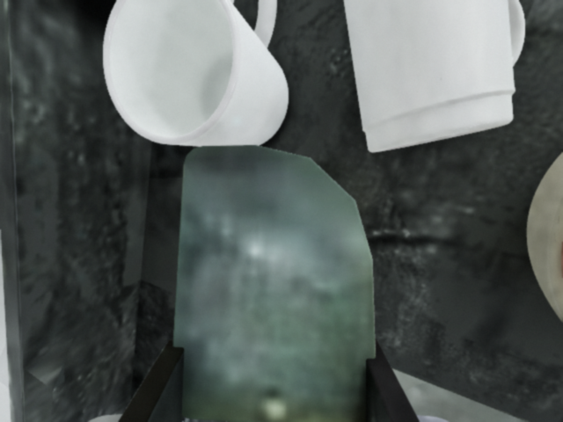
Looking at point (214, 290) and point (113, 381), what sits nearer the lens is point (214, 290).
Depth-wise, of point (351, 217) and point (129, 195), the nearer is point (351, 217).
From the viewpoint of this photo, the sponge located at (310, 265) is 8.6cm away.
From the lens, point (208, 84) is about 20.5cm away.
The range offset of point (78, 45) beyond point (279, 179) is 7.5cm.
